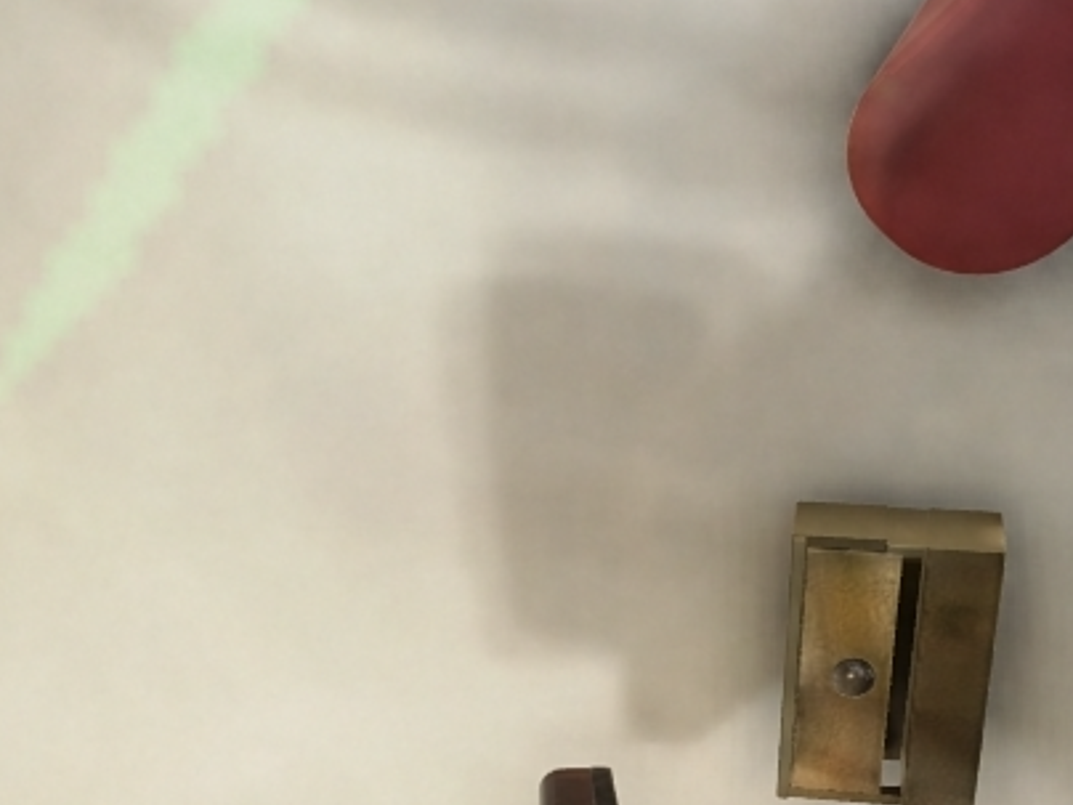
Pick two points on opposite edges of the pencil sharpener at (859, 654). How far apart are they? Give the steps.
Physical size ≈ 2.0 cm
Opposite edges: (786, 650), (992, 664)
Apparent size = √((992 - 786)² + (664 - 650)²) = 206 px
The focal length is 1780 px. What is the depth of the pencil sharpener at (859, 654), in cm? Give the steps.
Distance = focal length × physical size / apparent size = 1780 × 2.0 / 206 = 17.3 cm
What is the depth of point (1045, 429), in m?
0.165
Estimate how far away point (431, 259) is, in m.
0.166
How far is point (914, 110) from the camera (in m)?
0.139
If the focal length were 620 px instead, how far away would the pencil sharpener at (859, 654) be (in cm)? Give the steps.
Distance = focal length × physical size / apparent size = 620 × 2.0 / 206 = 6.0 cm
